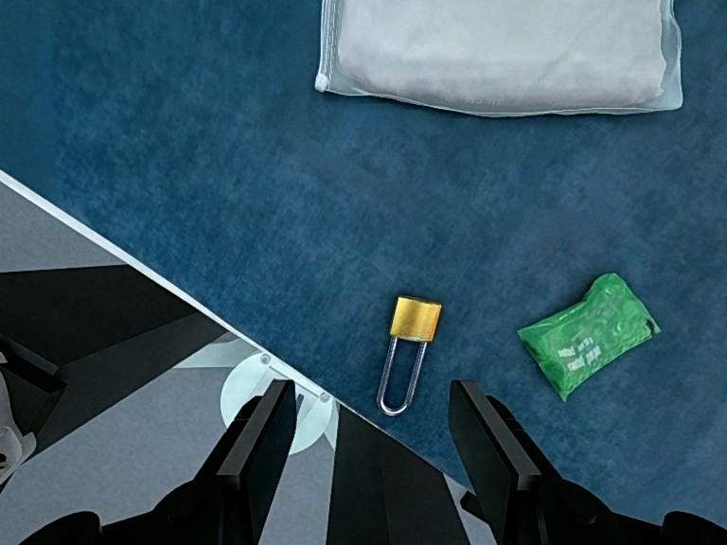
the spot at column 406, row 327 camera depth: 0.214 m
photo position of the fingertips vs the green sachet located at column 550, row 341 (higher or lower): Lower
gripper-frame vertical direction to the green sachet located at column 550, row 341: Down
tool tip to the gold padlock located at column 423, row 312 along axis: 0.123 m
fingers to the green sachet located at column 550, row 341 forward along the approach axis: 0.127 m
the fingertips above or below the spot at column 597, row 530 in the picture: Above
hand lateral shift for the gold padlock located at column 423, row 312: Right by 0.047 m
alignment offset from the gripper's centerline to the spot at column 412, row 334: Right by 0.037 m and down by 0.028 m
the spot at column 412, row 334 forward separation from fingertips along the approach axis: 0.121 m
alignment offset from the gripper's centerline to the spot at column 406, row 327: Right by 0.033 m and down by 0.022 m
